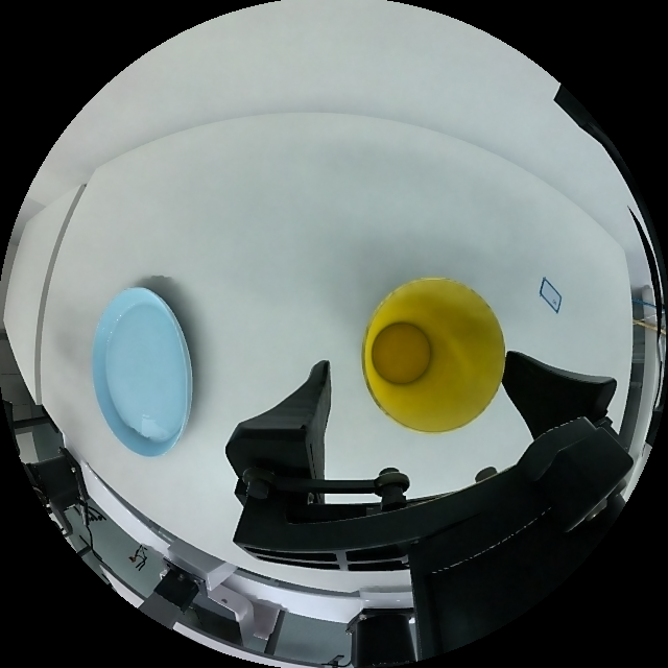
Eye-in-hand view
The yellow cup at (421,376) from the spot at pixel (385,374), distance? Round it. Tell me briefly. It comes to 0.03 metres.
The blue plate at (153,402) closer than 0.3 metres to the lens? yes
From where this photo was taken, how far away is the yellow cup at (421,376)? Round it. Tell me briefly. About 0.18 metres from the camera.
Report the depth value at the spot at pixel (224,111). Round it. Tell me briefly. Depth: 0.20 metres.
Is it more than 0.1 metres from the camera to the spot at pixel (125,455)? yes
